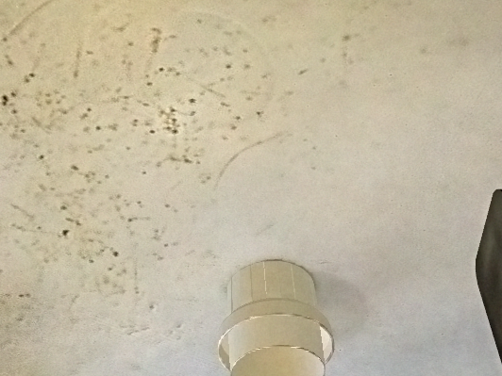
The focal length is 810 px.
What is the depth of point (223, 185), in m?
0.485
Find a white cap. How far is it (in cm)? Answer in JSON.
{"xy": [292, 353], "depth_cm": 53.3}
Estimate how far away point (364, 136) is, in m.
0.460
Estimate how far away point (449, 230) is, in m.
0.508
